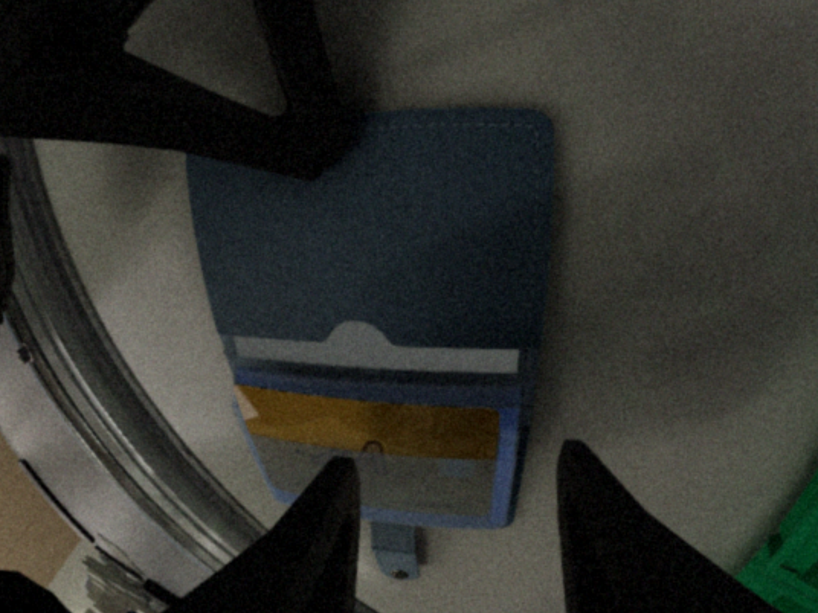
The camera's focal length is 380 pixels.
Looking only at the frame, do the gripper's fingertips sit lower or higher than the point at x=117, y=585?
Higher

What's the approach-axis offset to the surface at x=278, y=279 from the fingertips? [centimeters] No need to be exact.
3 cm

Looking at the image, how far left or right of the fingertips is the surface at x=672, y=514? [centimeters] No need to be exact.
11 cm right

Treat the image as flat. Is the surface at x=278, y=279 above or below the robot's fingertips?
Above

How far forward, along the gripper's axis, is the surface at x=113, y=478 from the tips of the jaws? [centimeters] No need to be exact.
3 cm

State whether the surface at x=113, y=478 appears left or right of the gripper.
Left

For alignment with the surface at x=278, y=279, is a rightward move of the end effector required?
No

